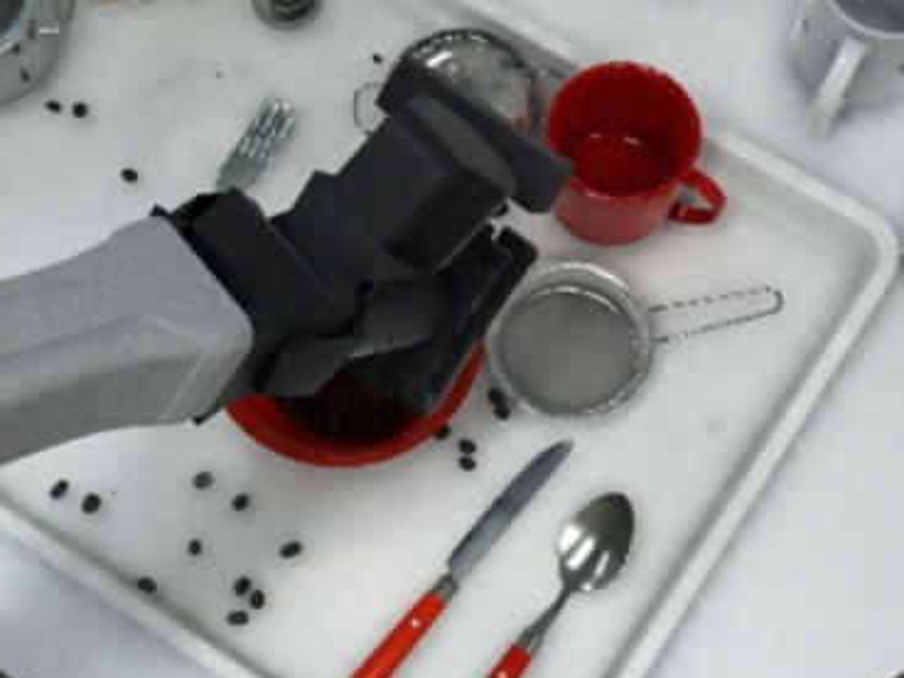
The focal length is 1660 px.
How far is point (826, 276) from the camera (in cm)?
102.4
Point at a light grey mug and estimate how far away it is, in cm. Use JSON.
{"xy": [836, 55], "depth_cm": 100.3}
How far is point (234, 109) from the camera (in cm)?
106.9
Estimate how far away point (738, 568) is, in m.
0.98
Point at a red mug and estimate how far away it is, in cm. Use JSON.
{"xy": [654, 119], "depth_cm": 101.6}
